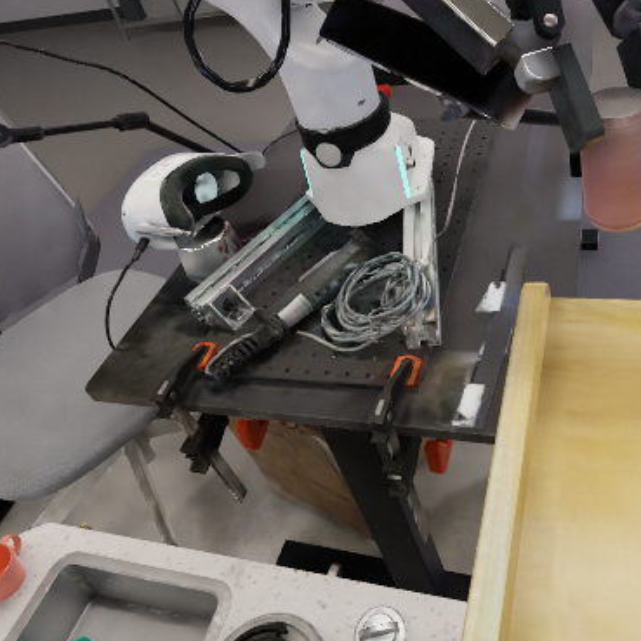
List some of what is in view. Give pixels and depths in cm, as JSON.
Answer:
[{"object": "coiled gray cable", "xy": [341, 299], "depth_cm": 77.2}, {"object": "headset", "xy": [209, 190], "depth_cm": 95.3}]

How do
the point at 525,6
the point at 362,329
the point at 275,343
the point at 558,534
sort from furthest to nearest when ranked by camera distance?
the point at 275,343 > the point at 362,329 > the point at 558,534 > the point at 525,6

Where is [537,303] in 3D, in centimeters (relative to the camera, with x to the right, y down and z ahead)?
(10.7, -0.9, 29.6)

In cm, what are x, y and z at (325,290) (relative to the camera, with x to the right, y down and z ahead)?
(1.2, -4.1, 79.1)

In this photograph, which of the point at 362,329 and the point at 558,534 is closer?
the point at 558,534

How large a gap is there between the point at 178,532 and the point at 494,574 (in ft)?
4.602

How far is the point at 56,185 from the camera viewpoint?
4.650 feet

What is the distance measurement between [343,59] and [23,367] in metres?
0.919

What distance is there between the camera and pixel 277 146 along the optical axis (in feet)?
3.954

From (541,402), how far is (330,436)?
628 mm

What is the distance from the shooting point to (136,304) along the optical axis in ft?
4.424

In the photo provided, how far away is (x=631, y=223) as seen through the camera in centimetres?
23.7

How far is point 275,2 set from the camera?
0.677m

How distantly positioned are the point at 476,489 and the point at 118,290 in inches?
33.91

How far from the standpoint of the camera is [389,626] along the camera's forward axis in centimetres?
65.8

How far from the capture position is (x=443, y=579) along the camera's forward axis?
3.958 ft

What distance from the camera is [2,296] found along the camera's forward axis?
1.471 metres
